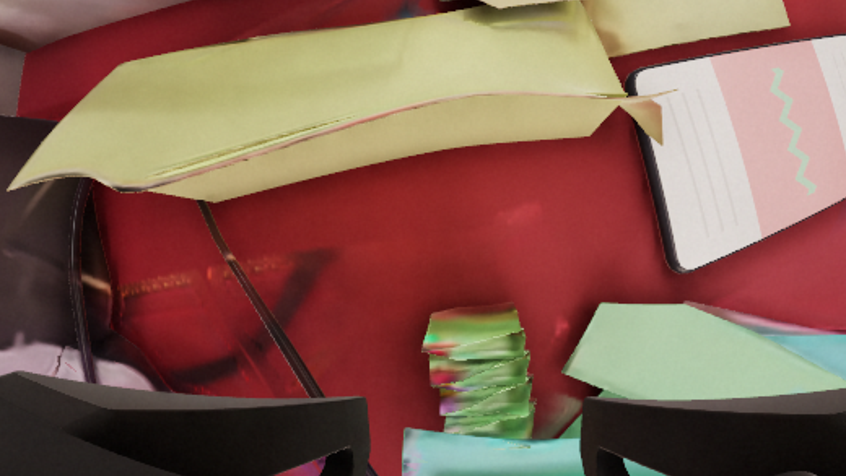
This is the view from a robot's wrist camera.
How close are the fingertips to the long yellow paper sheet at pixel [197, 124], distance-wise? In meters, please. Answer in JSON.
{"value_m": 0.120}
From the hand camera, give the phone's vertical offset from the gripper centerline. In meters, please. Answer in JSON. Use signs: + is up.
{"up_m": 0.084}
Is the green paper spring at pixel [485, 363] at a distance of less than 0.02 m from the tips of the gripper fingers? Answer in JSON.
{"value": false}
